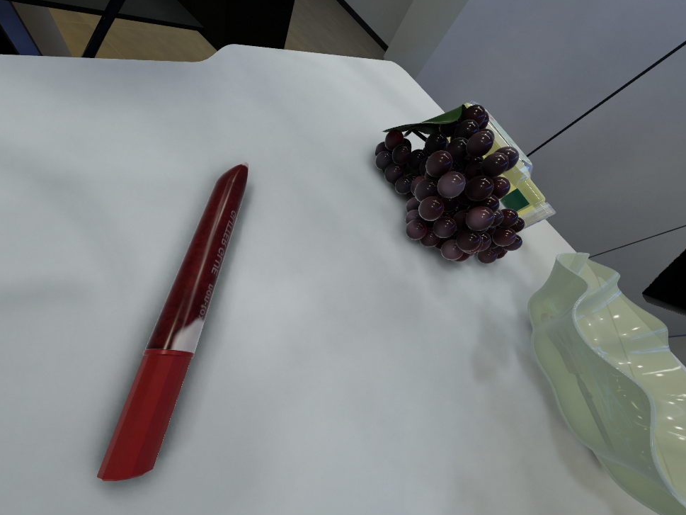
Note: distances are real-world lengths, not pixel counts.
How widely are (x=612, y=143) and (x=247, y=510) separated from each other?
0.967m

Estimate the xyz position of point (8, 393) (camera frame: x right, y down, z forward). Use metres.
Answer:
(-0.095, 0.039, 0.057)

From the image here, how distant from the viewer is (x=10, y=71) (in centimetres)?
9.5

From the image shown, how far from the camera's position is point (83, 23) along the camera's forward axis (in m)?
1.007

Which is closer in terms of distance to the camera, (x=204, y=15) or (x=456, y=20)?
(x=204, y=15)

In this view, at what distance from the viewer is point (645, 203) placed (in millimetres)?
618

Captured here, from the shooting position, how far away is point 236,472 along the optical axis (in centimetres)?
7.2

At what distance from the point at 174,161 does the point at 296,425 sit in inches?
5.64

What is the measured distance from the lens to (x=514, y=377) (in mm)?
172

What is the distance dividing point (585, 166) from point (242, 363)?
0.949 meters

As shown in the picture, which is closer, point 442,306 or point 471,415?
point 471,415

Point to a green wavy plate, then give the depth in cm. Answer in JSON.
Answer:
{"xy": [625, 352], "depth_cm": 23.9}

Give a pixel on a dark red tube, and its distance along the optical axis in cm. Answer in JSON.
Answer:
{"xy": [185, 292], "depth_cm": 7.7}

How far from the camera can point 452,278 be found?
194mm

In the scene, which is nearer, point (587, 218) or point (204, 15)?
point (204, 15)

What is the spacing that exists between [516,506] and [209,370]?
0.602 ft

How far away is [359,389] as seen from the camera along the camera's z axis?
10.6 cm

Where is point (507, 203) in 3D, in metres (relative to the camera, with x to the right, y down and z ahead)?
(0.235, -0.075, 0.317)

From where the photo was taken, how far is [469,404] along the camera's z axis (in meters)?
0.137
